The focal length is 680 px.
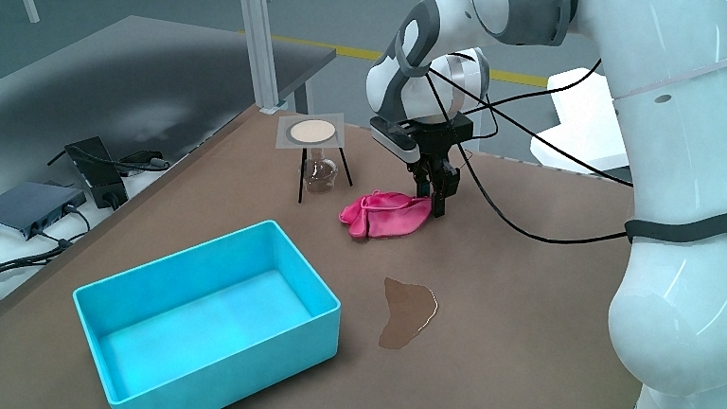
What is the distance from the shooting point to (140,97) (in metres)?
1.752

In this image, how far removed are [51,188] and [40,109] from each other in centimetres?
45.7

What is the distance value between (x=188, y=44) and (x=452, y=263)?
1.256 metres

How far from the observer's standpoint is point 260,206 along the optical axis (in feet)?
4.254

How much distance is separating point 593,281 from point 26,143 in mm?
1276

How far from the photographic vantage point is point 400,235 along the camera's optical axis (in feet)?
3.944

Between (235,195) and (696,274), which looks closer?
(696,274)

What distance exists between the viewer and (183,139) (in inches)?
61.48

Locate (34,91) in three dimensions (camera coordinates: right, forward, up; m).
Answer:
(-0.874, 1.802, 0.301)

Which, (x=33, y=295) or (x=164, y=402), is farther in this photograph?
(x=33, y=295)

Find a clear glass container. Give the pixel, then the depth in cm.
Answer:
(315, 174), 128.3 cm

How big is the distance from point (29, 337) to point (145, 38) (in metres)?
1.278

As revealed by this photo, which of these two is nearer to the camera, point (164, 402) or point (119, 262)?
point (164, 402)

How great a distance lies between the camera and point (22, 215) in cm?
128.4

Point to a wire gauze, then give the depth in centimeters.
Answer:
(303, 133), 126.9 centimeters

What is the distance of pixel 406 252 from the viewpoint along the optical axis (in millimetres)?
1171

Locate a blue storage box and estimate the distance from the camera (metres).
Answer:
(171, 346), 1.010 metres

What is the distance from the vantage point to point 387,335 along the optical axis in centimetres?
101.4

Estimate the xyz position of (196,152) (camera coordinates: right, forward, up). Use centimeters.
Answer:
(-35.7, 144.9, 11.0)

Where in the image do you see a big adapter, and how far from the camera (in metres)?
(110, 182), 1.319 metres

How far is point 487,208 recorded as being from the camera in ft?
4.146

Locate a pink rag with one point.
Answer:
(382,205)
